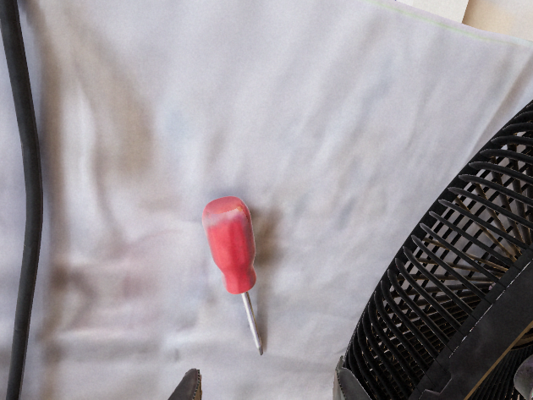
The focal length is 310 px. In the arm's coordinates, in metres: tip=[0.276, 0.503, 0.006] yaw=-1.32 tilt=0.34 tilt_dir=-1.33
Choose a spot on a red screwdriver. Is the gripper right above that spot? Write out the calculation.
Red screwdriver: pixel (237, 264)
Where the gripper would land: (226, 265)
Gap right in the image ≈ 0.005 m
Gap up in the image ≈ 0.001 m
Image right, in the arm's axes = (cos(yaw), sin(yaw)) = (cos(-1.32), sin(-1.32)) = (0.248, -0.969)
Image up, in the arm's axes = (-sin(yaw), cos(yaw)) = (0.969, 0.248)
Move = gap right * image right + gap up * image up = 0.005 * (0.248, -0.969) + 0.001 * (0.969, 0.248) = (0.002, -0.005) m
New position = tip + move = (0.276, 0.503) + (0.002, -0.005) = (0.278, 0.498) m
Distance to move = sqrt(0.002^2 + (-0.005)^2) = 0.005 m
Lined up (within 0.02 m)? 0.005 < 0.02, so yes
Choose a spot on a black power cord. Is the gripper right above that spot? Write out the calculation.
Black power cord: pixel (18, 83)
Where the gripper would land: (226, 265)
Gap right in the image ≈ -0.068 m
Gap up in the image ≈ 0.079 m
Image right, in the arm's axes = (cos(yaw), sin(yaw)) = (cos(-1.32), sin(-1.32)) = (0.248, -0.969)
Image up, in the arm's axes = (-sin(yaw), cos(yaw)) = (0.969, 0.248)
Move = gap right * image right + gap up * image up = -0.068 * (0.248, -0.969) + 0.079 * (0.969, 0.248) = (0.060, 0.085) m
New position = tip + move = (0.276, 0.503) + (0.060, 0.085) = (0.336, 0.588) m
Distance to move = sqrt(0.060^2 + 0.085^2) = 0.104 m
Lined up (within 0.02 m)? 0.104 >= 0.02, so no
